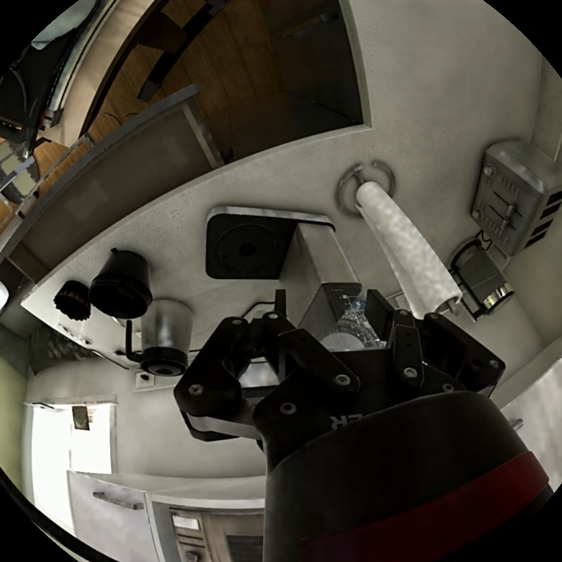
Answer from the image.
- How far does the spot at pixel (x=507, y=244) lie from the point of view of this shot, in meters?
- 0.428 metres
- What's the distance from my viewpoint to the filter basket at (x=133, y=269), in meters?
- 0.422 metres
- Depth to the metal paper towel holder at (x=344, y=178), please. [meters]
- 0.420 metres
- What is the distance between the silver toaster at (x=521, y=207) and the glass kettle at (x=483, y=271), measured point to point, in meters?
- 0.313 metres
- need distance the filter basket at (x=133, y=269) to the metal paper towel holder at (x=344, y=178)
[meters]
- 0.457 metres
